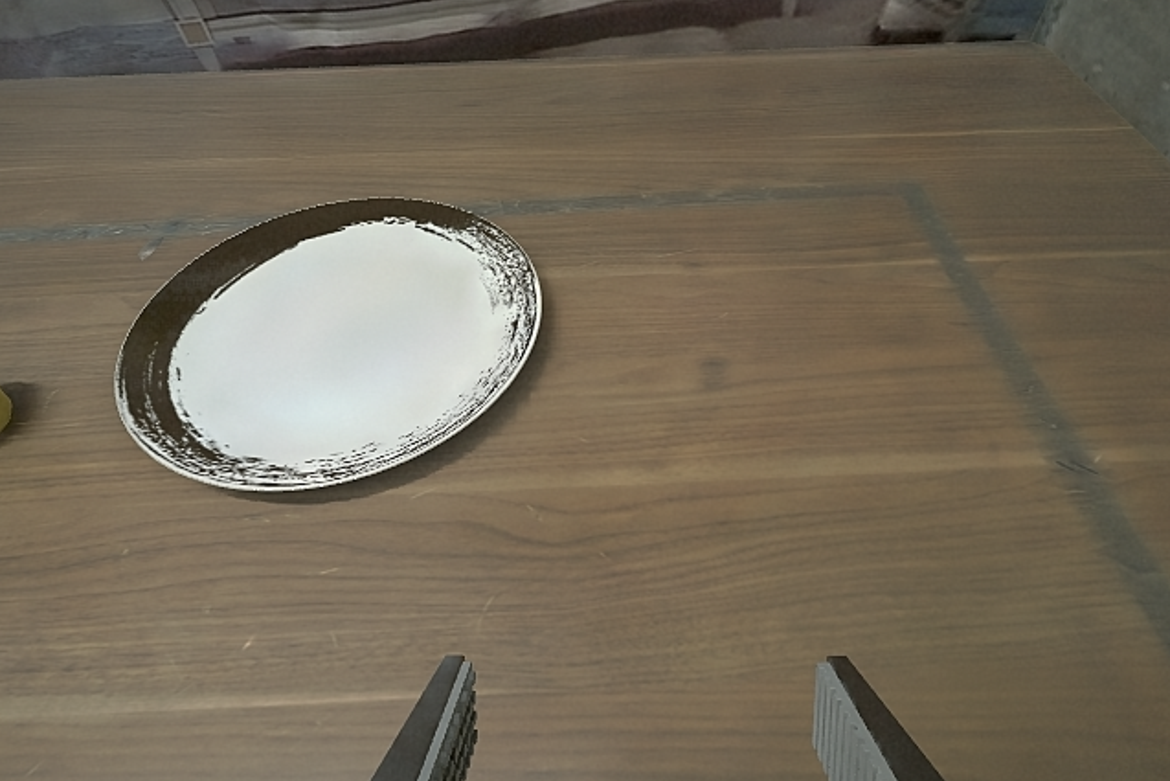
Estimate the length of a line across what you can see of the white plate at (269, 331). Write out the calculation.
Actual span ~ 25.9 cm
Edge pixels: (119, 414), (536, 275)
Span in the image = sqrt((536 - 119)**2 + (414 - 275)**2) = 440 px
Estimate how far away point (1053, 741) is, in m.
0.29
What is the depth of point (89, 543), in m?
0.35
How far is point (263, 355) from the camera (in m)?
0.43
